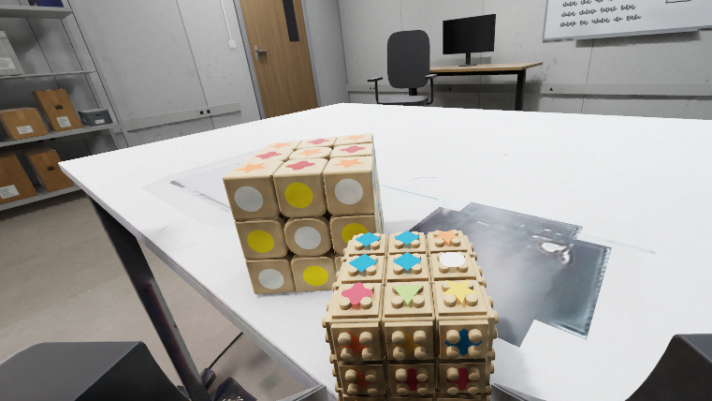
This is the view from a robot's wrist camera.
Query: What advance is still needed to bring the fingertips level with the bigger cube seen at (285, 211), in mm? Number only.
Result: 75
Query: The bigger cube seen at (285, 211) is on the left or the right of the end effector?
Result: left
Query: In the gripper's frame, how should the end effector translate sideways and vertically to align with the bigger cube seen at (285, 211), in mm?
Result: left by 75 and up by 57
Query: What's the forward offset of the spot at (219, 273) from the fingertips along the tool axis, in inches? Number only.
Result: 4
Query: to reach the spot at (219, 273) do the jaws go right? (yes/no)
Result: No
